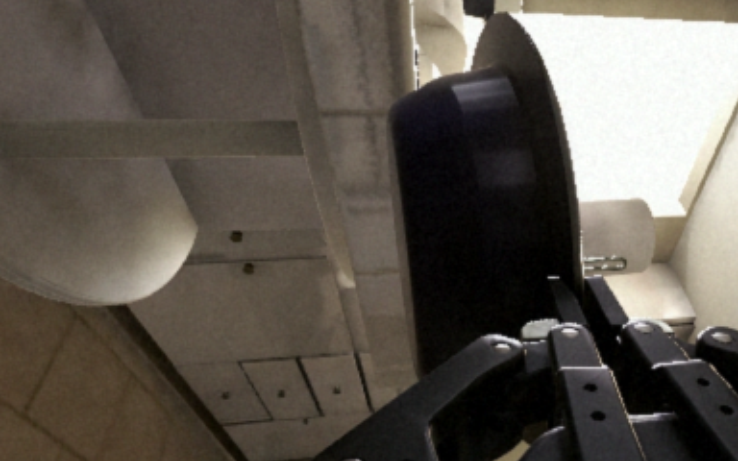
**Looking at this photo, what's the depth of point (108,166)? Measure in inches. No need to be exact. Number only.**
26

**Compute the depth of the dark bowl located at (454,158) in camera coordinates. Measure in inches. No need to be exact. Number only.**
7

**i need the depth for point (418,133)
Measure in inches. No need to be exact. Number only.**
8

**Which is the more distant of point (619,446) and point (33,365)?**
point (33,365)

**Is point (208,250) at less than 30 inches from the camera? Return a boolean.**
false

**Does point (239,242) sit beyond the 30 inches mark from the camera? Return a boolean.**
true

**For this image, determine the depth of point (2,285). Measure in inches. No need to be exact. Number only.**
56

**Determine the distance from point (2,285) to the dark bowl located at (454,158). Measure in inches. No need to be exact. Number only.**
58

